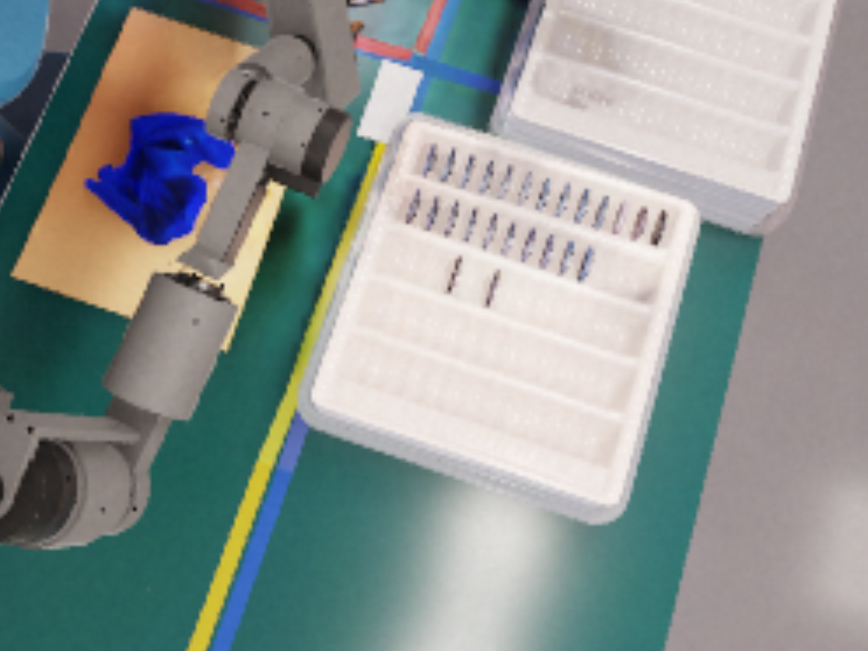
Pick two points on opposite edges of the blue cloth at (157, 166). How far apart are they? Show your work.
True size ≈ 10.6 cm
Opposite edges: (129, 145), (204, 202)
Apparent size = √((204 − 129)² + (202 − 145)²) = 94 px
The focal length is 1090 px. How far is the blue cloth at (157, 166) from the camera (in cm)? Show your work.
Distance from the camera = focal length × true size ÷ apparent size = 1090 × 10.6 ÷ 94 = 122.9 cm
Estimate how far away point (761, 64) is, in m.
1.254
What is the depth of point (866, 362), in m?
2.017
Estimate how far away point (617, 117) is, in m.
1.229
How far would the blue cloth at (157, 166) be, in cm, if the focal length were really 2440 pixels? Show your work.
Distance from the camera = focal length × true size ÷ apparent size = 2440 × 10.6 ÷ 94 = 275.1 cm
